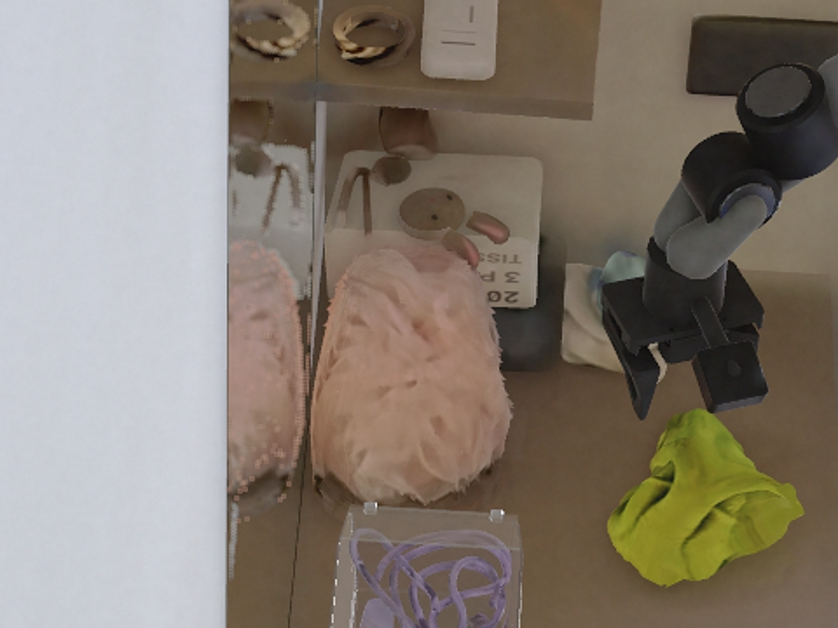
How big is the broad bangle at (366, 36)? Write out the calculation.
Real span ≈ 5.8 cm
Endpoints: (333, 36), (415, 36)
Apparent span = 415 − 333 = 82 px
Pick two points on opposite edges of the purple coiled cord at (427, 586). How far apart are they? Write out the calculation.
Real span ≈ 9.6 cm
Endpoints: (368, 583), (504, 590)
Apparent span = √((504 − 368)² + (590 − 583)²) = 136 px
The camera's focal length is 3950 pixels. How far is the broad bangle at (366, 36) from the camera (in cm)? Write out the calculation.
Depth = focal length × real span ÷ apparent span = 3950 × 5.8 ÷ 82 = 279.4 cm
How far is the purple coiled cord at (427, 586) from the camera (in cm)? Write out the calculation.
Depth = focal length × real span ÷ apparent span = 3950 × 9.6 ÷ 136 = 278.8 cm
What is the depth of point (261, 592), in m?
2.38
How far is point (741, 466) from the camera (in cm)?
292.2
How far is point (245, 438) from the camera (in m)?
2.11
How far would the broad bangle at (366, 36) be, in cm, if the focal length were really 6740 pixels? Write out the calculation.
Depth = focal length × real span ÷ apparent span = 6740 × 5.8 ÷ 82 = 476.7 cm
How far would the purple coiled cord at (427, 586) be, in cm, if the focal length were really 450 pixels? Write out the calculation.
Depth = focal length × real span ÷ apparent span = 450 × 9.6 ÷ 136 = 31.8 cm
